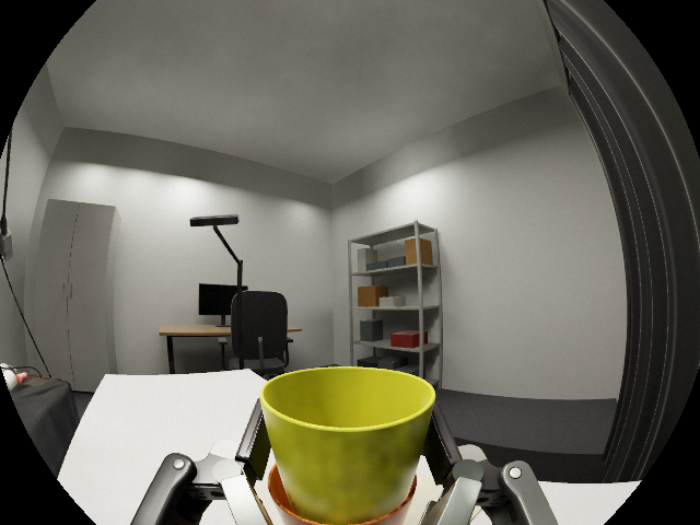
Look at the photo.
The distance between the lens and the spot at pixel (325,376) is 5.3 in.
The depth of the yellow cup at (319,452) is 2.5 in.
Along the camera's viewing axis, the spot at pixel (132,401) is 16.5 in out.
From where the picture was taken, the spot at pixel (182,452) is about 11.6 in away.
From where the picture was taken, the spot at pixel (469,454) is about 2.9 in away.
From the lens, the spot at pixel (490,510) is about 2.1 in away.
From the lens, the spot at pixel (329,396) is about 5.2 in away.
